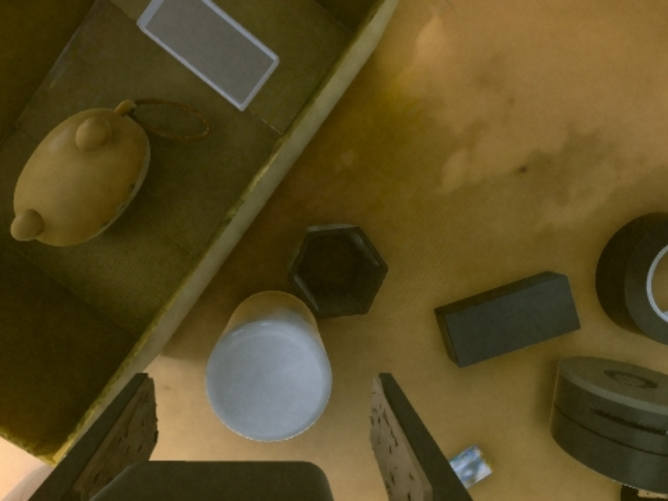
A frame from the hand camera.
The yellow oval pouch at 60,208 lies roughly 0.109 m from the fingertips.
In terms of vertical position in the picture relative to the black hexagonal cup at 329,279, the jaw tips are further down.
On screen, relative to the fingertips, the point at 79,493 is lower.
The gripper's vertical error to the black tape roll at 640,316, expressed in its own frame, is 0.008 m up.
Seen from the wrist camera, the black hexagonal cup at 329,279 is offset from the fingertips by 0.031 m right.
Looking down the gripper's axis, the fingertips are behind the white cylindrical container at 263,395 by 0.021 m.
